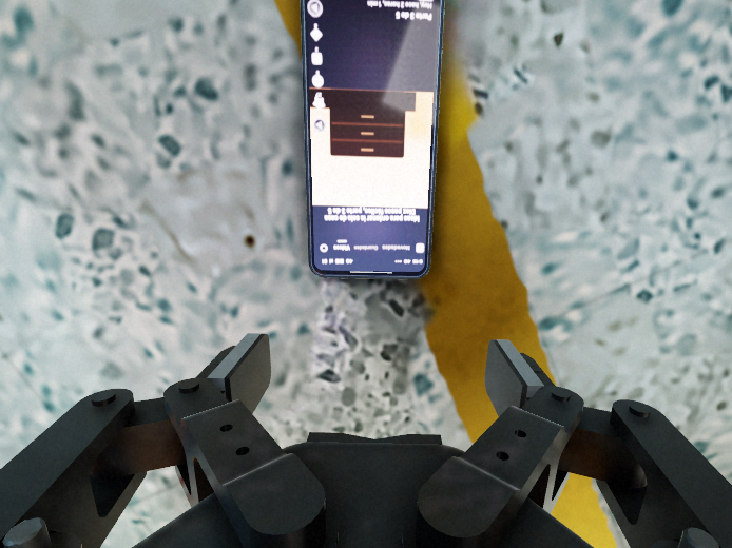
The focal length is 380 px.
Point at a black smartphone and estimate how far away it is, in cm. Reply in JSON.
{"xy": [347, 84], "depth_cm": 20.8}
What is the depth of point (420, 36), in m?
0.203
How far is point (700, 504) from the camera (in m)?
0.070
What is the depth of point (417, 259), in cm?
23.5
